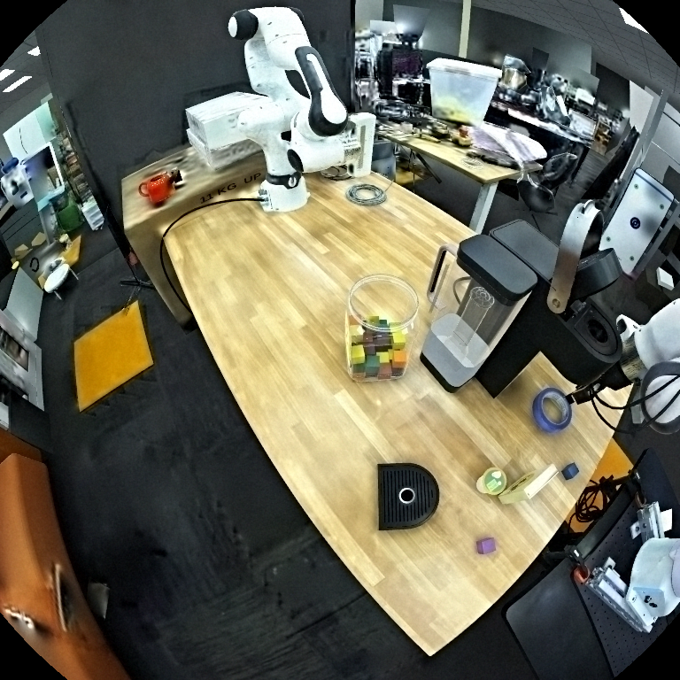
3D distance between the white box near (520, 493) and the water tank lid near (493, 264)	37.7 cm
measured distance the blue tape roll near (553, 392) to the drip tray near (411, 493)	40.4 cm
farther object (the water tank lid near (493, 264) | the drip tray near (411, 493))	The drip tray
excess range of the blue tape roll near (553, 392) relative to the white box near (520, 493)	15.9 cm
